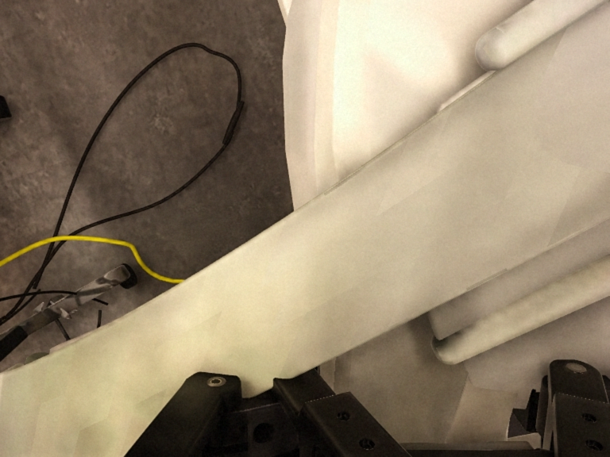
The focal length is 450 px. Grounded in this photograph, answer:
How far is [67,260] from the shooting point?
108.3 centimetres

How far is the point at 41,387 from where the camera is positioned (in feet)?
0.44

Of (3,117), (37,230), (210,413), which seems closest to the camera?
(210,413)

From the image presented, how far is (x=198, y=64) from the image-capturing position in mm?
1019

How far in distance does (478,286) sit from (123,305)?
3.734 feet

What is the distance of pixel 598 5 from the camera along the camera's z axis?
9.9 centimetres

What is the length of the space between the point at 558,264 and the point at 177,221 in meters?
1.05

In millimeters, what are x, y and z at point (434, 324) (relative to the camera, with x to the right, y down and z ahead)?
(33, 24, 113)

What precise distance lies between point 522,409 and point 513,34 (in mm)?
101

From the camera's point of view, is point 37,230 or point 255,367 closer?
point 255,367

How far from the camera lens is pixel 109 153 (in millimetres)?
1040

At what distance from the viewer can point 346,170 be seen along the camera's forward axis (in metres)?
0.11

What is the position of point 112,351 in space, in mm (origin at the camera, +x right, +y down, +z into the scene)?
(-52, 33, 123)

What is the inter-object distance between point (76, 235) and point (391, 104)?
111.7cm

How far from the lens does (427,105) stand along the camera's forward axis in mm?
110

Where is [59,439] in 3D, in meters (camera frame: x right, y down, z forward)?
(-0.071, 0.061, 0.131)

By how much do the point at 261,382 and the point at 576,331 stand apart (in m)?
0.08

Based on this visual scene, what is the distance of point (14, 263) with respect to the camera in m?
1.07

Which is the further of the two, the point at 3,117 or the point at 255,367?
the point at 3,117

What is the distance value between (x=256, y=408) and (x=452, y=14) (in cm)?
10.6

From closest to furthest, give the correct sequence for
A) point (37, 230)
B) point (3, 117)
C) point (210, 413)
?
point (210, 413)
point (3, 117)
point (37, 230)

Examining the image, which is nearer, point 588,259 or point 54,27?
point 588,259

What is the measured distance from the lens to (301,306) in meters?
0.11
